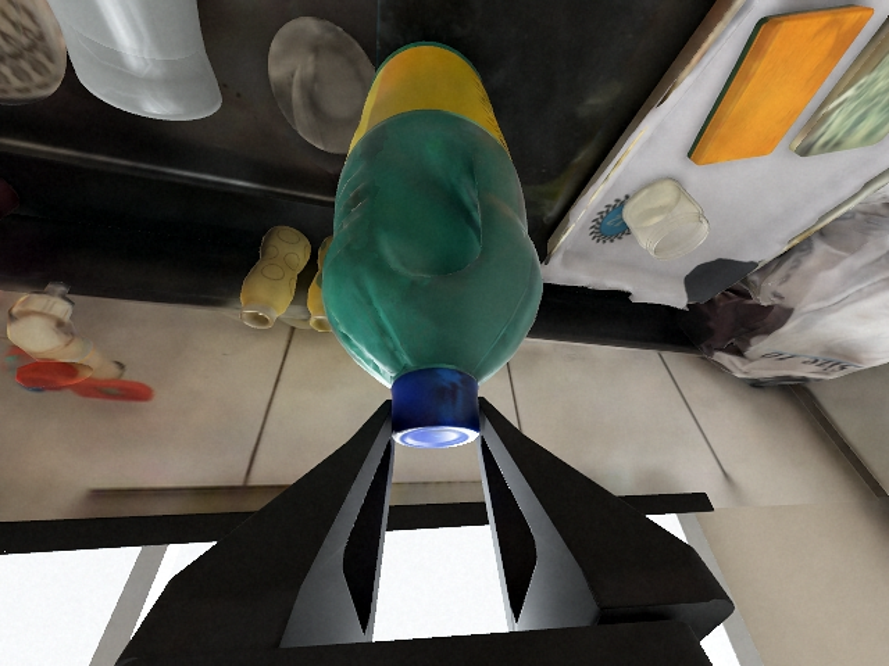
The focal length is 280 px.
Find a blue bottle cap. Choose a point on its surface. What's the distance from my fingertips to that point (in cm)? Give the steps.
Where the fingertips would meet: pixel (435, 410), depth ≈ 11.5 cm
Blue bottle cap: pixel (421, 397), depth ≈ 9.4 cm
Ahead = object depth - fingertip depth = 9.4 - 11.5 = -2.1 cm
Right of the fingertips ≈ -0.4 cm
Down from the fingertips ≈ -1.0 cm
Total distance = √(ahead² + right² + down²) = √((-2.1)² + (-0.4)² + (-1.0)²) = 2.4 cm
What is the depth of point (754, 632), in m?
0.308
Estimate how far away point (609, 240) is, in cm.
39.7
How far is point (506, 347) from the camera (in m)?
0.112
